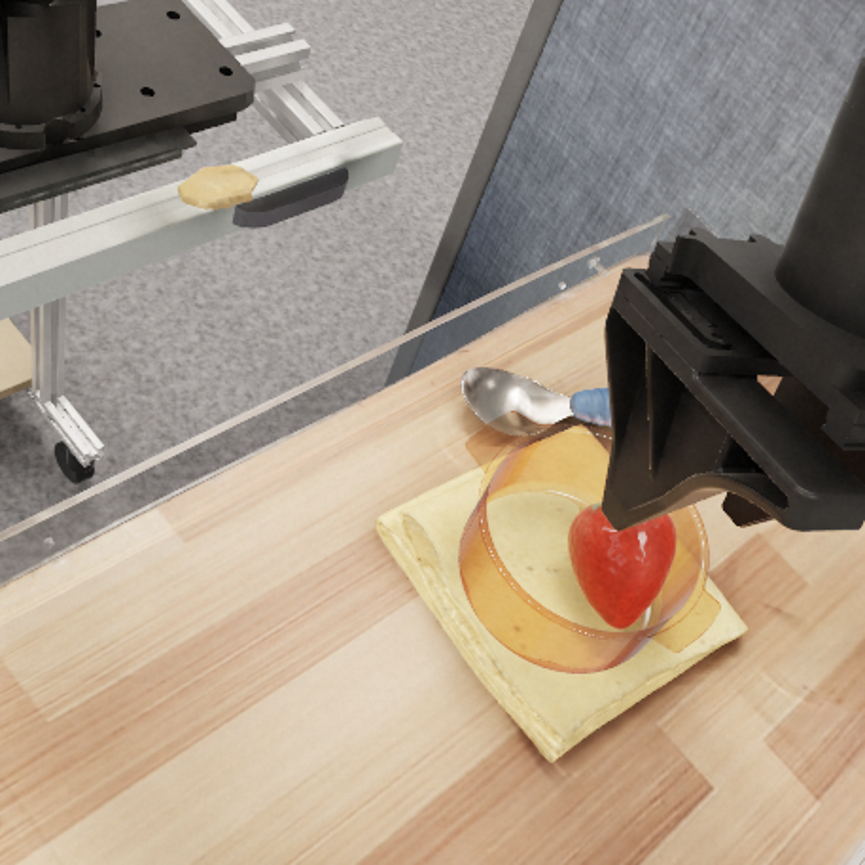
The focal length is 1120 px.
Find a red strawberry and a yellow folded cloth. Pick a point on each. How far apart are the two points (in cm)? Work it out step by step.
Red strawberry: at (599, 557), depth: about 39.7 cm
Yellow folded cloth: at (549, 699), depth: about 39.2 cm
Offset across the image: about 5.2 cm
Depth offset = 39.7 - 39.2 = 0.5 cm
Total distance = sqrt(offset across the image^2 + depth offset^2) = sqrt(5.2^2 + 0.5^2) = 5.2 cm
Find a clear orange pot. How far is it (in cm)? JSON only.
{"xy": [542, 455], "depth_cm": 42.1}
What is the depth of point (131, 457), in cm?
108.7
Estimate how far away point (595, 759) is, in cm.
39.6
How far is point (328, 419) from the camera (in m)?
0.439
